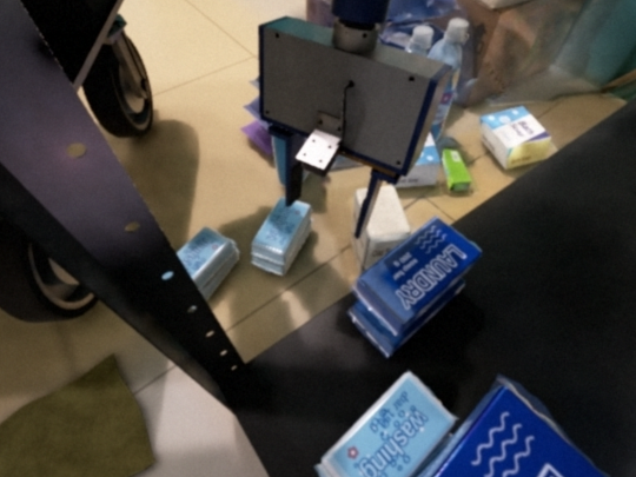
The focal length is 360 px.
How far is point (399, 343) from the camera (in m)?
0.369
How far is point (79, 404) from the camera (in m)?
0.429
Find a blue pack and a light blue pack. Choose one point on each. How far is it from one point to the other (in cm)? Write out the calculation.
Blue pack: at (437, 266), depth ≈ 35.6 cm
Light blue pack: at (283, 233), depth ≈ 50.6 cm
Offset in the image plane ≈ 17.2 cm
Depth offset = 50.6 − 35.6 = 15.0 cm
Straight-line distance = √(offset in the image plane² + depth offset²) = √(17.2² + 15.0²) = 22.8 cm
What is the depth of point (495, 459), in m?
0.180
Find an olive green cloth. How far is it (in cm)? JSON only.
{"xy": [44, 468], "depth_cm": 39.0}
